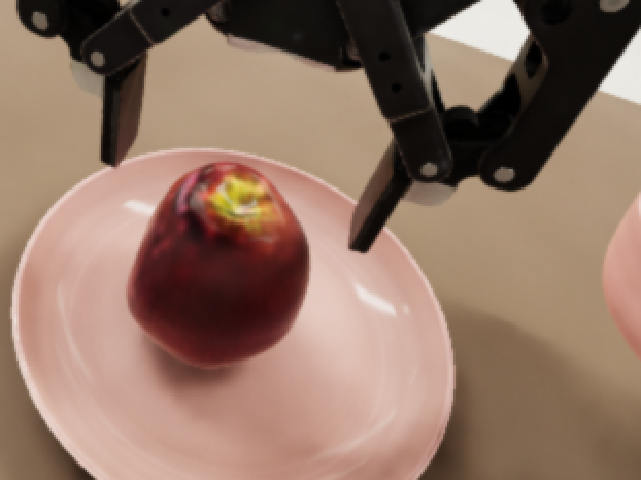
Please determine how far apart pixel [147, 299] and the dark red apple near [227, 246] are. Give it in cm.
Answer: 4.0 cm
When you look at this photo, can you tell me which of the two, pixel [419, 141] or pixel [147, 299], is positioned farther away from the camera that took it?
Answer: Pixel [147, 299]
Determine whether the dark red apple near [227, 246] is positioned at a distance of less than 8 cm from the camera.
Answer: No
